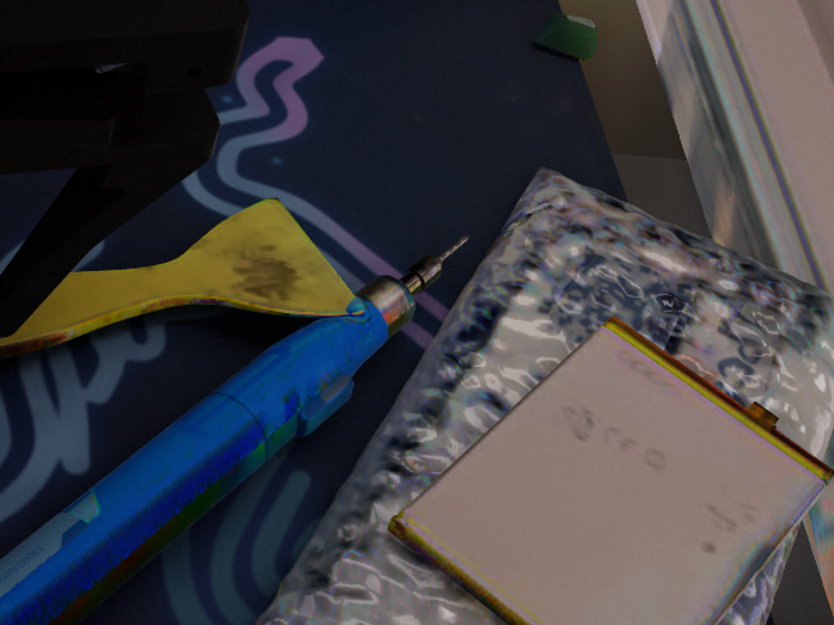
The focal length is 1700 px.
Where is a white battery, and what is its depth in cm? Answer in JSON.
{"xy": [617, 520], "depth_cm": 37.2}
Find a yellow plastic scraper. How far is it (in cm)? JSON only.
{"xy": [287, 281], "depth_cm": 40.8}
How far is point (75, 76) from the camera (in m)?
0.30
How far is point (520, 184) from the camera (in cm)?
46.8
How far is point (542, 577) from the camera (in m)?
0.36
